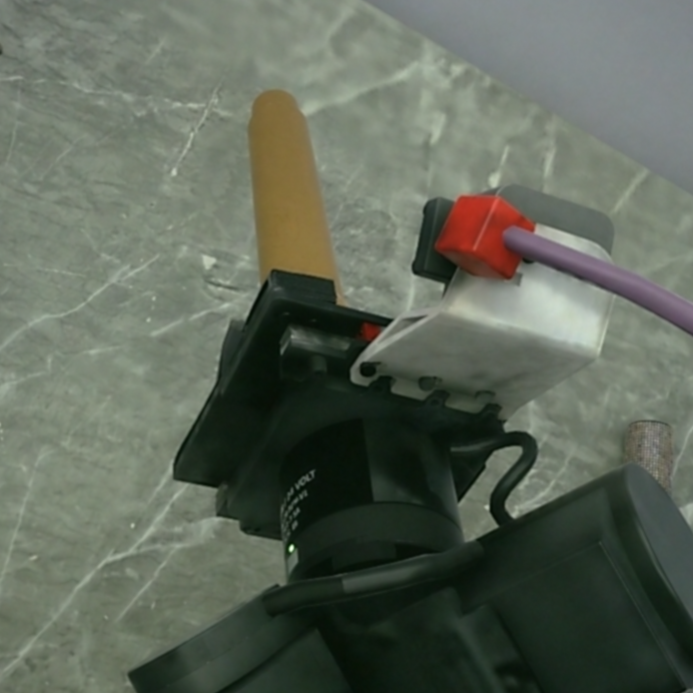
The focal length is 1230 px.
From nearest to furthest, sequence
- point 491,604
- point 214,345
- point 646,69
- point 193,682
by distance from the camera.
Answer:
point 193,682
point 491,604
point 214,345
point 646,69

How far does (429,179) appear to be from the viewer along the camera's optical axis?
3.065ft

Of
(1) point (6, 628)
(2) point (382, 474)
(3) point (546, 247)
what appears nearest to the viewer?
(3) point (546, 247)

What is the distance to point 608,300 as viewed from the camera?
0.359 metres

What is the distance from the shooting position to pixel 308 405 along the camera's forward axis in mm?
381

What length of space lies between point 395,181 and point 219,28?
171mm

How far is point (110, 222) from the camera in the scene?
2.683ft

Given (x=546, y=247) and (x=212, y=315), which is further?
(x=212, y=315)

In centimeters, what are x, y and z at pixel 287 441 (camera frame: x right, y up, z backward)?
(-1.9, -3.0, -39.2)

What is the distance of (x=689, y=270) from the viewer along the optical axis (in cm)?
101.0

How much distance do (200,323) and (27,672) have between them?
0.816ft

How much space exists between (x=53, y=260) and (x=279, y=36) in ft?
0.849

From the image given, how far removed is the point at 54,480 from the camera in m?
0.747

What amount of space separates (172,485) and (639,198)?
474 millimetres

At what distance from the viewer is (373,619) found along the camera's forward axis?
33.6 centimetres

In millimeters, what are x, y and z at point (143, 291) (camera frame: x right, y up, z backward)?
(-134, 37, -811)

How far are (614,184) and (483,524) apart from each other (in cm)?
32.4

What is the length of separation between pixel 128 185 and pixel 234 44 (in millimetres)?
148

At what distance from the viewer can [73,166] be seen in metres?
0.820

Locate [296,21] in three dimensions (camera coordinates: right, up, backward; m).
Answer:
(-0.038, 0.247, -0.932)

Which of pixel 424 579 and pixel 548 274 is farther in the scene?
pixel 548 274

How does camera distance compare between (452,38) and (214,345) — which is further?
(452,38)

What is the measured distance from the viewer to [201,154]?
86.2 cm
